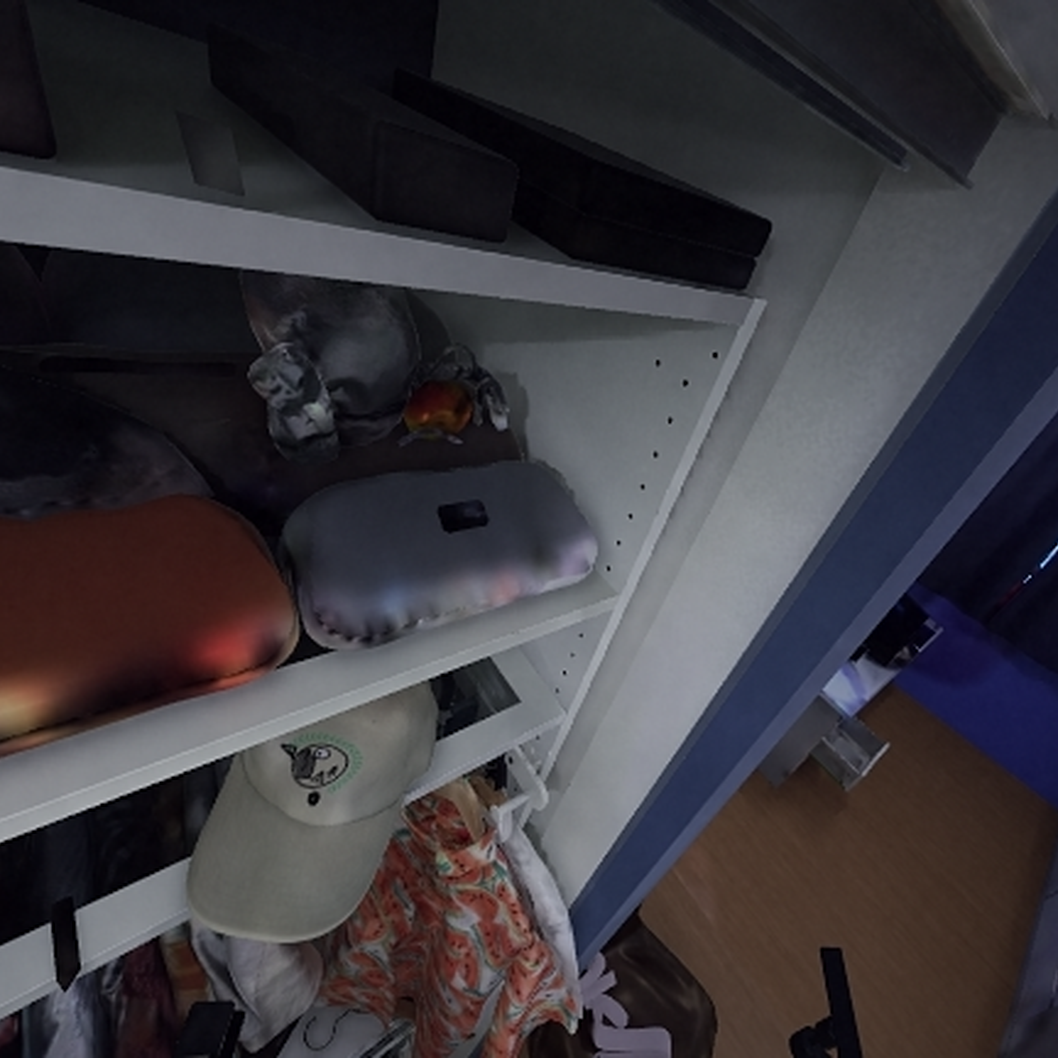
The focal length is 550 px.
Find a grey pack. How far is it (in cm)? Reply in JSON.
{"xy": [424, 571], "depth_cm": 40.8}
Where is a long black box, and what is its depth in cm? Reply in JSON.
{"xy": [302, 106], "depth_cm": 23.5}
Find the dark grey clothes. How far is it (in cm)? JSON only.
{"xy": [28, 434], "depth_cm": 27.5}
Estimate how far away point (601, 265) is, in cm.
28.0
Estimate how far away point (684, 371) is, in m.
0.413
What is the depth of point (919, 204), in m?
0.319
